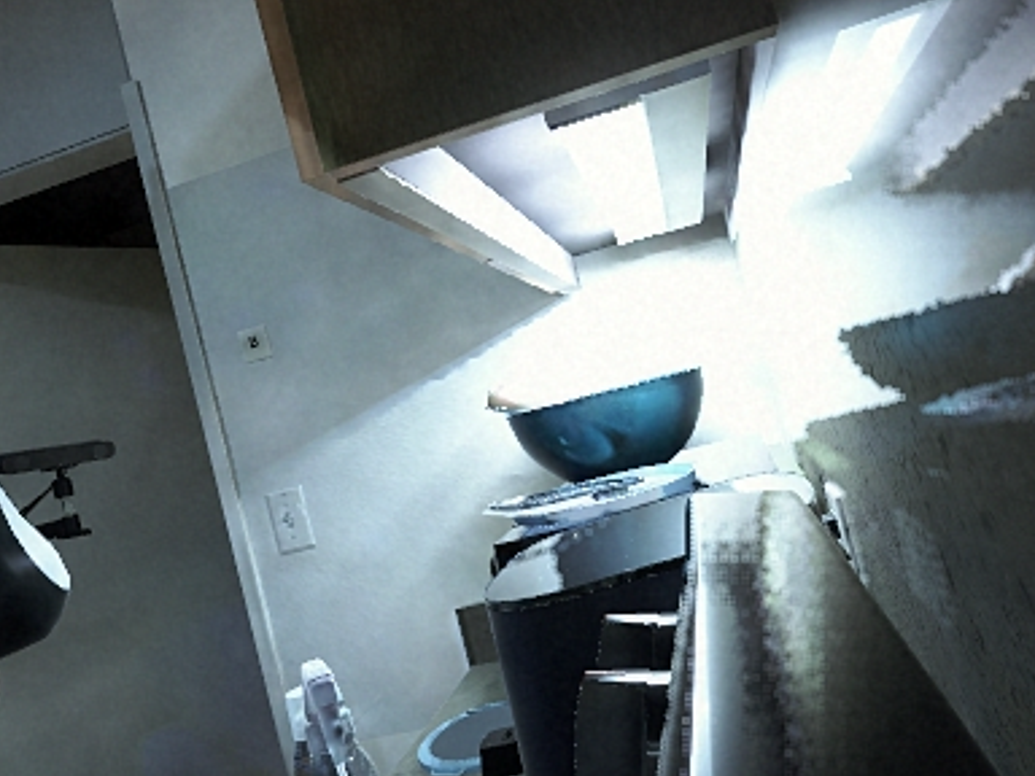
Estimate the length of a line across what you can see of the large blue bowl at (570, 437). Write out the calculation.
Actual size ≈ 24.5 cm
Opposite edges: (525, 453), (700, 410)
Apparent size = √((700 − 525)² + (453 − 410)²) = 180 px
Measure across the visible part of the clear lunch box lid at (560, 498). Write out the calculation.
Actual size ≈ 18.2 cm
Opposite edges: (490, 514), (646, 481)
Apparent size = √((646 − 490)² + (514 − 481)²) = 159 px
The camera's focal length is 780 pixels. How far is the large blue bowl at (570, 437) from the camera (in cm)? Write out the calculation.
Distance from the camera = focal length × actual size ÷ apparent size = 780 × 24.5 ÷ 180 = 106.2 cm
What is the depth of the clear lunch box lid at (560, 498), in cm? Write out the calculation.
Distance from the camera = focal length × actual size ÷ apparent size = 780 × 18.2 ÷ 159 = 89.3 cm
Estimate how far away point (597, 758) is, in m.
0.30
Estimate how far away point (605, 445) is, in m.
1.01
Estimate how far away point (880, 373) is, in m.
0.41
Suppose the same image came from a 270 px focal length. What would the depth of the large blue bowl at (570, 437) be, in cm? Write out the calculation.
Distance from the camera = focal length × actual size ÷ apparent size = 270 × 24.5 ÷ 180 = 36.8 cm
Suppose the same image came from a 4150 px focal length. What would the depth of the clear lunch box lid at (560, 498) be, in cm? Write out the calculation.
Distance from the camera = focal length × actual size ÷ apparent size = 4150 × 18.2 ÷ 159 = 475.0 cm
